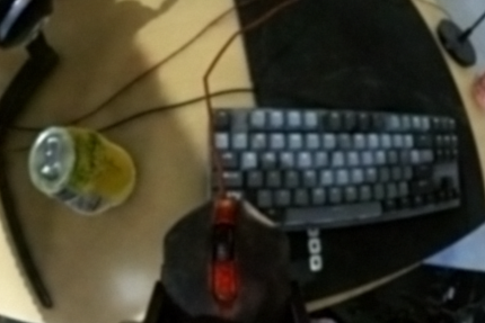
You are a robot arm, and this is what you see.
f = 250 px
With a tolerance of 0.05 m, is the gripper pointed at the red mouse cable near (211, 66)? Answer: Nope
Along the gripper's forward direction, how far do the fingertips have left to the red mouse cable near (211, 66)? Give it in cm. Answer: Approximately 9.0 cm
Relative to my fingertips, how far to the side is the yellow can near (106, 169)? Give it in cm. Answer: Left by 10.8 cm
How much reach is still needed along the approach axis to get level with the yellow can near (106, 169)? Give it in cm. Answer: Approximately 9.8 cm
